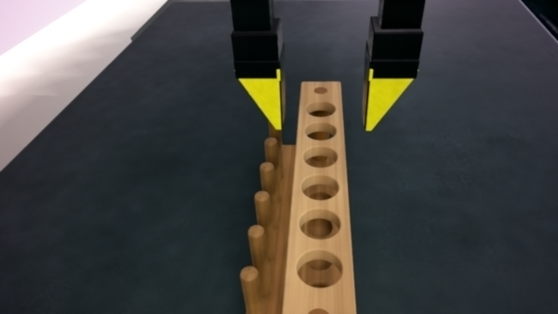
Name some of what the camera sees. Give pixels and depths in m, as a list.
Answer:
- wooden test tube rack (301,244): 0.221 m

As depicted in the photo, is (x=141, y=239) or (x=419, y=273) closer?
(x=419, y=273)

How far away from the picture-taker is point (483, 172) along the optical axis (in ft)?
1.26

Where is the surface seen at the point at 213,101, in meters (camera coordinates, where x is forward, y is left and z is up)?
(0.508, 0.080, 0.068)

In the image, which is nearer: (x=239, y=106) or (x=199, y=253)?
(x=199, y=253)

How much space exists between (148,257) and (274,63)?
0.20m

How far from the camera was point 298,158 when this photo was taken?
27.8cm

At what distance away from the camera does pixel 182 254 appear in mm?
326

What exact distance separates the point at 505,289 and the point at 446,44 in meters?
0.41

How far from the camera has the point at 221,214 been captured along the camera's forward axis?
35.8 cm

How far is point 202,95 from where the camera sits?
521 millimetres

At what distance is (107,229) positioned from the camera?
1.153ft

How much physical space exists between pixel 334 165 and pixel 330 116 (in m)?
0.06

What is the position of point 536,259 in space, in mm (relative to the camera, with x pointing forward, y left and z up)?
(306, -191, -76)

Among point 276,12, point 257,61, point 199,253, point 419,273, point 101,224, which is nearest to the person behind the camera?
point 257,61

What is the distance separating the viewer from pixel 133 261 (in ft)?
1.06

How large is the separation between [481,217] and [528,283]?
64mm

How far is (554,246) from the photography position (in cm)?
31.4
